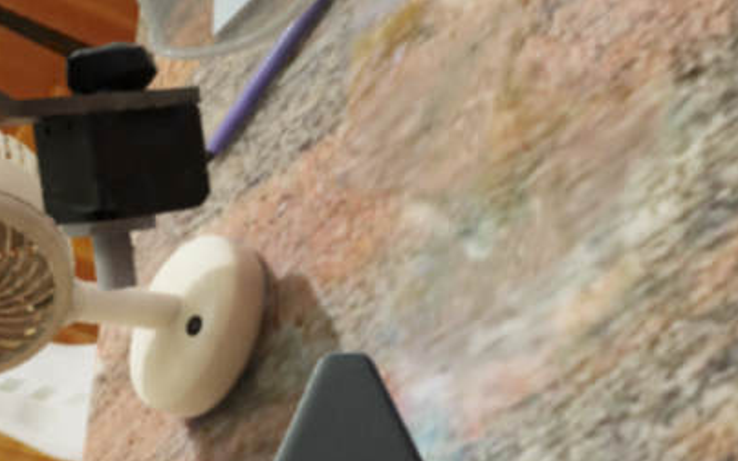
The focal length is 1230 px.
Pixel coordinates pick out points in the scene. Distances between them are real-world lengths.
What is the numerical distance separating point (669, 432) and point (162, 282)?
0.876 feet

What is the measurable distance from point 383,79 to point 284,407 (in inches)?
5.41

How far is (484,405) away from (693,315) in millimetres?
78

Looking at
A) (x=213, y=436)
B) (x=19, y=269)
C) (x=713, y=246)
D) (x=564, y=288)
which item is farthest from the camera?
(x=213, y=436)

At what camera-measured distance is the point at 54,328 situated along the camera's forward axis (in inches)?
17.63

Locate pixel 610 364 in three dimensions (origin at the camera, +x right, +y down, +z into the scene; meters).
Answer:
(0.068, 0.038, 0.347)

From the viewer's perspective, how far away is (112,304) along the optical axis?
1.570ft

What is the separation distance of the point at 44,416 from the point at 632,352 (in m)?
1.378

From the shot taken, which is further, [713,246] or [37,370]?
[37,370]

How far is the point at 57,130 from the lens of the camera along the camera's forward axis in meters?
0.231

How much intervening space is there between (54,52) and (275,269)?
1.623 meters

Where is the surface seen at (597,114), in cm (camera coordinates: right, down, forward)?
(7.2, -3.7, 39.0)

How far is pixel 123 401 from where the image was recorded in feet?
1.873

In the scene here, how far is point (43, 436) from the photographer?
1.607m

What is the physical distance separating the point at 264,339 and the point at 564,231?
15.9 centimetres

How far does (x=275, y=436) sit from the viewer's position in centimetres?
46.3

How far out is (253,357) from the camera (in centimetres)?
49.6

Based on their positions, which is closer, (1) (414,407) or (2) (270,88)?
(1) (414,407)

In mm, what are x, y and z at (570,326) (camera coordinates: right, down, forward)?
(59, 28, 365)

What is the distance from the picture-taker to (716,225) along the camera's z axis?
0.336 meters

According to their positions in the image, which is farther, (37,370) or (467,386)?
(37,370)

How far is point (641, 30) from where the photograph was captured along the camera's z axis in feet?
1.275

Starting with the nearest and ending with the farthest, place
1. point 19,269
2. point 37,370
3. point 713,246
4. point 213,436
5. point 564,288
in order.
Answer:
point 713,246
point 564,288
point 19,269
point 213,436
point 37,370
